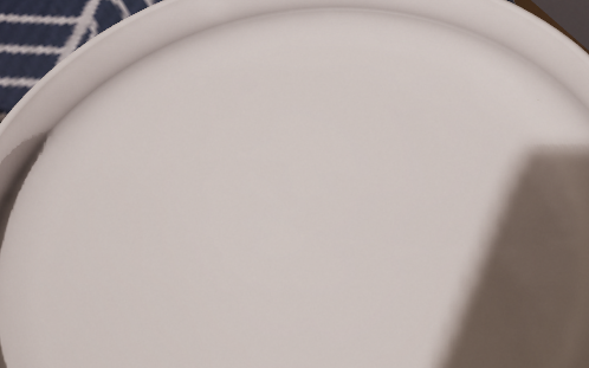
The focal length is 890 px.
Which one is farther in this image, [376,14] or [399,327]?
[376,14]

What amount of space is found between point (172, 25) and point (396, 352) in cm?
3.9

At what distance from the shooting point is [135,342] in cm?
6.7

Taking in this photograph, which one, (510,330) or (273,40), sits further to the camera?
(273,40)

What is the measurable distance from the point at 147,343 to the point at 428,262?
0.022 m

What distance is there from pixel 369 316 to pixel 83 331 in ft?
0.071

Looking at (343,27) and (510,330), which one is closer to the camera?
(510,330)

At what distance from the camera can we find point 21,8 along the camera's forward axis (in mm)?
227

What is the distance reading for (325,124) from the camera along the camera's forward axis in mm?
77

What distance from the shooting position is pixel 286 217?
0.071m

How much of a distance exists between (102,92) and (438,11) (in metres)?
0.032

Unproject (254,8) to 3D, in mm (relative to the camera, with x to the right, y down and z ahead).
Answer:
(-4, -17, 86)

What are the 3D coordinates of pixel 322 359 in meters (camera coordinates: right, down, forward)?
(0.002, 0.013, 0.064)

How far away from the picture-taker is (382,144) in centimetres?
7.5

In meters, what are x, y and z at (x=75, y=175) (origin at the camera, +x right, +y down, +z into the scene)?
(-0.019, -0.001, 0.078)

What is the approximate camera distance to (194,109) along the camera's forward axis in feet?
0.263

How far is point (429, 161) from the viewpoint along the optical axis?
0.073m

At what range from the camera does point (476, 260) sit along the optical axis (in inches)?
2.64

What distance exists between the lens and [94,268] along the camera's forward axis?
0.234 feet

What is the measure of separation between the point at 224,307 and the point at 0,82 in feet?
0.528

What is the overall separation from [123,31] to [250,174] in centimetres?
1.9
